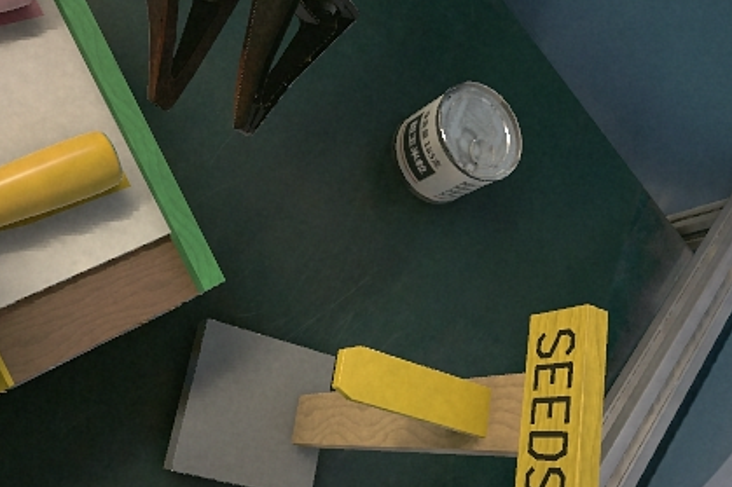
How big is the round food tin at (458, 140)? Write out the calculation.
Actual size ~ 9.3 cm
Edges: (396, 172), (513, 114)
Size in pixels = sqrt((513 - 396)**2 + (172 - 114)**2) = 131 px
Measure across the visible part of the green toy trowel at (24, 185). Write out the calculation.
Actual size ~ 2.4 cm
Edges: (15, 160), (35, 214)
Size in pixels = sqrt((35 - 15)**2 + (214 - 160)**2) = 58 px
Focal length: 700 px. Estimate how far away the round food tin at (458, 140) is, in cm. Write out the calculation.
Depth = focal length * actual size / size in pixels = 700 * 9.3 / 131 = 49.7 cm
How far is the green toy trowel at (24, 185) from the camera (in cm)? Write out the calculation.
Depth = focal length * actual size / size in pixels = 700 * 2.4 / 58 = 29.0 cm
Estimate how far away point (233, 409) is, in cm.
41.7
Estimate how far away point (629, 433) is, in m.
0.45
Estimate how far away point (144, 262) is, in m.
0.34
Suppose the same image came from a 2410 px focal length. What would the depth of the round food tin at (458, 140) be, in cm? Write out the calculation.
Depth = focal length * actual size / size in pixels = 2410 * 9.3 / 131 = 171.1 cm
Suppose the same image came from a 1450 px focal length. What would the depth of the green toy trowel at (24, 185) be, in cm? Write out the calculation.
Depth = focal length * actual size / size in pixels = 1450 * 2.4 / 58 = 60.0 cm
